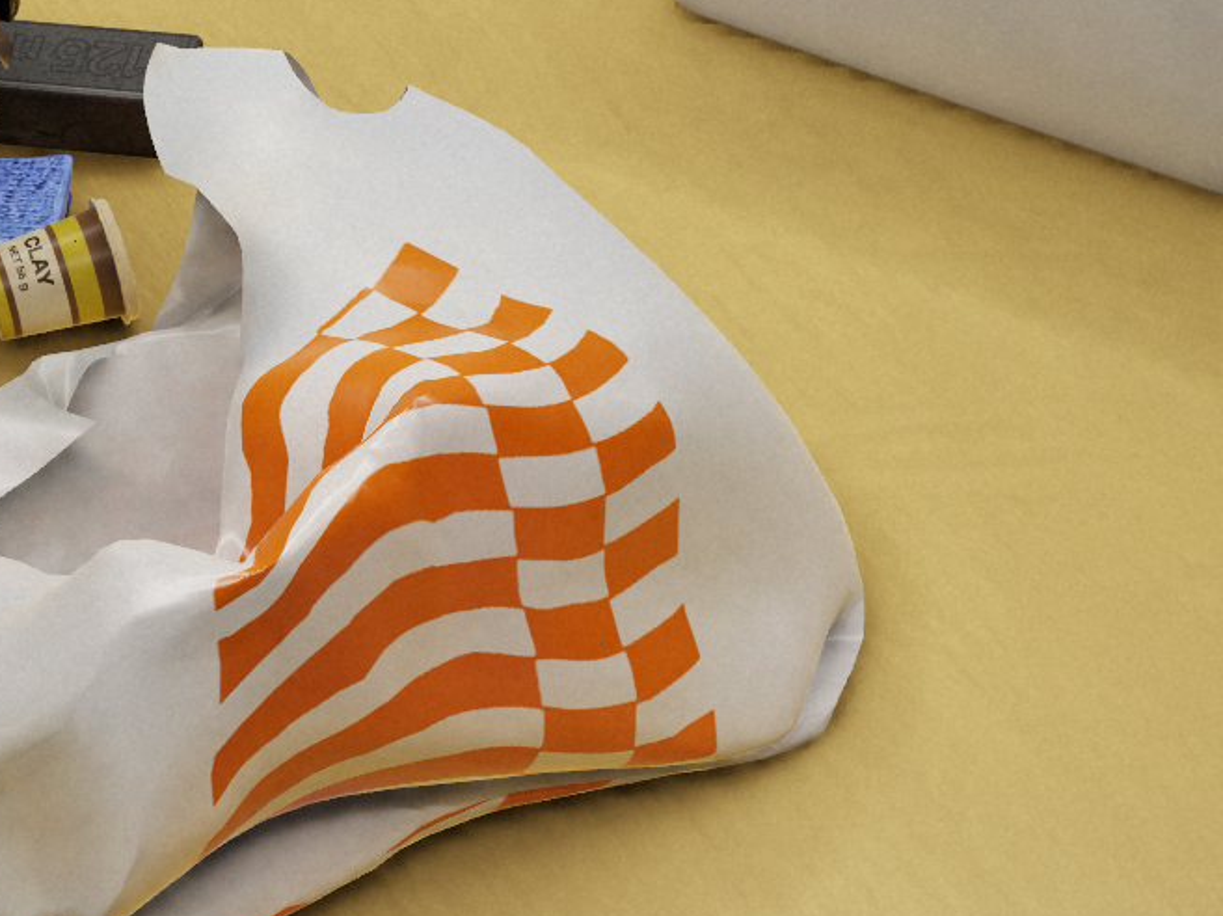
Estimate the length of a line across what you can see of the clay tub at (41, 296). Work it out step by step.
Physical size: about 4.0 cm
Opposite edges: (35, 230), (63, 327)
Size in pixels = sqrt((63 - 35)^2 + (327 - 230)^2) = 101 px
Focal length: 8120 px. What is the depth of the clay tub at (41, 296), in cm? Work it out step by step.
Depth = focal length * physical size / size in pixels = 8120 * 4.0 / 101 = 321.6 cm
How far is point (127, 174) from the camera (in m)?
3.304
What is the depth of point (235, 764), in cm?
284.8
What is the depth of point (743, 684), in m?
2.986
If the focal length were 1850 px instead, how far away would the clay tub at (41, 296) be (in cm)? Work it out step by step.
Depth = focal length * physical size / size in pixels = 1850 * 4.0 / 101 = 73.3 cm
